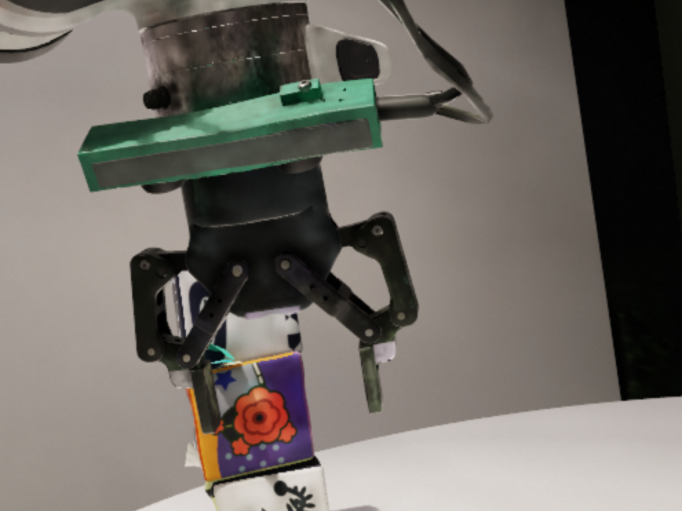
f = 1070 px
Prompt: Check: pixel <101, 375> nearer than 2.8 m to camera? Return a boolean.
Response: True

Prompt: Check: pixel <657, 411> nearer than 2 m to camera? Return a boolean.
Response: True

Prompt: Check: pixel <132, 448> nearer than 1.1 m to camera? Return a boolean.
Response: False

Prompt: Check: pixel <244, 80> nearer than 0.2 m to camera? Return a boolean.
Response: False

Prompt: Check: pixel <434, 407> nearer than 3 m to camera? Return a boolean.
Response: True

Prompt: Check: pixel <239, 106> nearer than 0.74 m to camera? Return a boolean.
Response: True

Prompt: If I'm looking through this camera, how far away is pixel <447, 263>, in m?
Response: 1.63 m.

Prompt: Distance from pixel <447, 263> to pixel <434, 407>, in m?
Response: 0.22 m.

